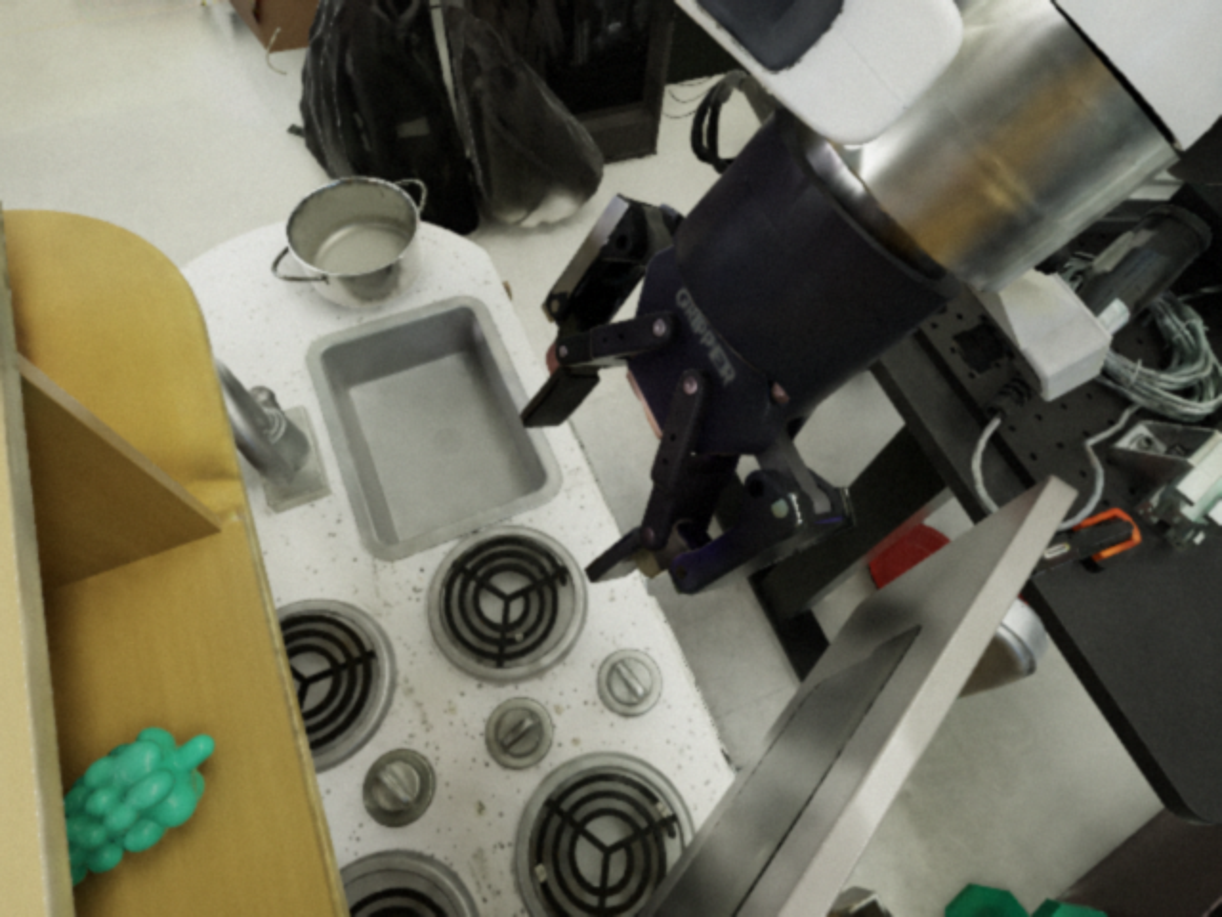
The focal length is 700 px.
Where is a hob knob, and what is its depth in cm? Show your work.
Location: (636, 688)
Endpoints: (630, 659), (630, 706)
Size in pixels = 706 - 659 = 47 px
True size ~ 3.6 cm
Distance from the camera = focal length * true size / size in pixels = 700 * 3.6 / 47 = 53.6 cm
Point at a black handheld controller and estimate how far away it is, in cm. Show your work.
Location: (1146, 264)
Endpoints: (1121, 237), (1165, 288)
Size in pixels = sqrt((1165 - 1121)**2 + (288 - 237)**2) = 67 px
True size ~ 5.3 cm
Distance from the camera = focal length * true size / size in pixels = 700 * 5.3 / 67 = 55.4 cm
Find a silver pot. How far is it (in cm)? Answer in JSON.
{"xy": [375, 216], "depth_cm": 75.6}
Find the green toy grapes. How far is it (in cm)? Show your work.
Location: (107, 810)
Endpoints: (105, 756), (160, 838)
Size in pixels = sqrt((160 - 105)**2 + (838 - 756)**2) = 99 px
True size ~ 3.9 cm
Distance from the camera = focal length * true size / size in pixels = 700 * 3.9 / 99 = 27.6 cm
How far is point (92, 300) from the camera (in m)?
0.41
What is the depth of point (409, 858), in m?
0.50
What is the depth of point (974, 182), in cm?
15.2
